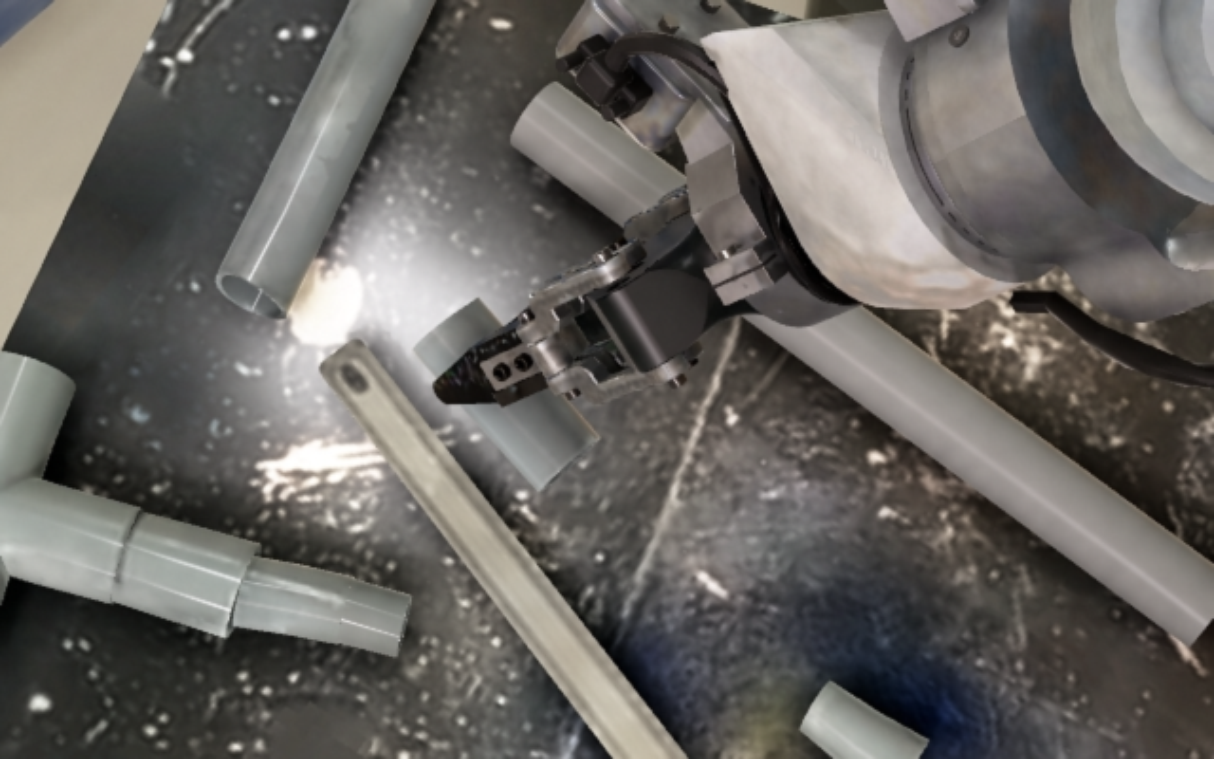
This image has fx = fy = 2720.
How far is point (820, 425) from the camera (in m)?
0.922
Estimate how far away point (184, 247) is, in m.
0.934
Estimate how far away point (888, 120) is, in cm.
67.4
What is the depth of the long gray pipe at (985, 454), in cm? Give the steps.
Real size ≈ 2.7 cm
Endpoints: (966, 481), (1014, 417)
Apparent size = √((1014 - 966)² + (481 - 417)²) = 80 px
Depth = focal length · real size / apparent size = 2720 · 2.7 / 80 = 91.8 cm
